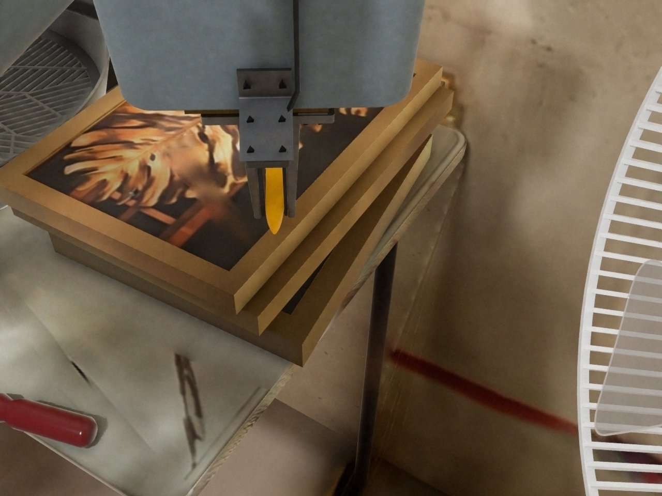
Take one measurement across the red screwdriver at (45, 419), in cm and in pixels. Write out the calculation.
True size ≈ 2.1 cm
Edge pixels: (41, 436), (50, 405)
Size in pixels = √((50 − 41)² + (436 − 405)²) = 32 px
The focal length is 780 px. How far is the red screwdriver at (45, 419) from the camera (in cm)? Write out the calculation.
Depth = focal length × true size ÷ size in pixels = 780 × 2.1 ÷ 32 = 51.2 cm
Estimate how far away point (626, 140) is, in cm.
47.6
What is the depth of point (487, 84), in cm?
72.2
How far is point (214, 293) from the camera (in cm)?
51.2
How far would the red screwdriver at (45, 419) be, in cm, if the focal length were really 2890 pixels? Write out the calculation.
Depth = focal length × true size ÷ size in pixels = 2890 × 2.1 ÷ 32 = 189.7 cm
